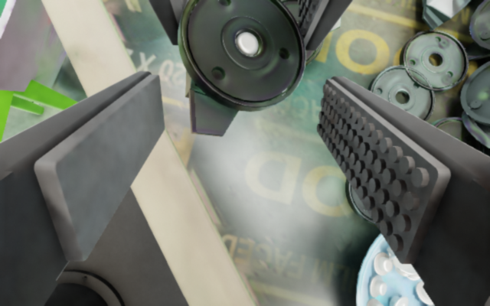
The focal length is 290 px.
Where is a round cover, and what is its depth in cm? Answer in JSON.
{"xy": [415, 60], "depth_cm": 19.2}
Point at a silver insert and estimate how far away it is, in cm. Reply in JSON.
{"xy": [374, 288], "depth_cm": 16.2}
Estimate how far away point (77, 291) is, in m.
0.425
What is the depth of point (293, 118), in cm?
18.8
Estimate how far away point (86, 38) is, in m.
0.185
